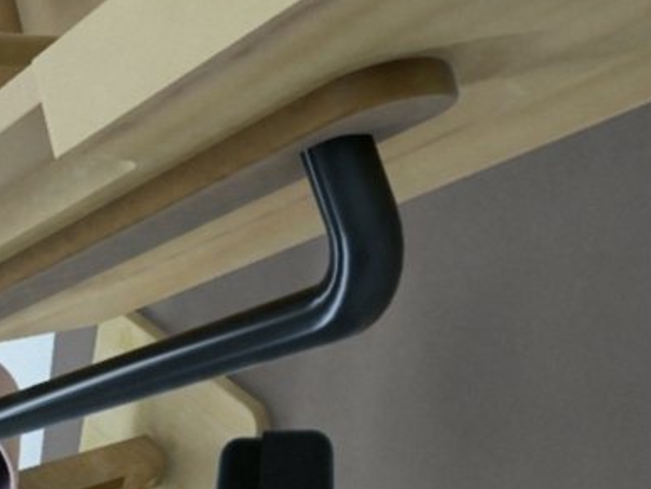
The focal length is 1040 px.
Is point <151, 200> in front of point <182, 63>, as seen from the camera?
Nope.
If you measured from the camera, would point <270, 370> or point <240, 197> be closer?
Looks like point <240, 197>.
Tell me the distance between the camera and point <423, 375>. I need it in centimeters.
Looks like 52.1 cm.
How far would I have to move to get from point <423, 375> to point <163, 226> in a straight line (centimeters)?
Approximately 34.4 cm.
How distant is point <566, 0> from point <182, 63> (centimeters)?
5.3 cm or so.
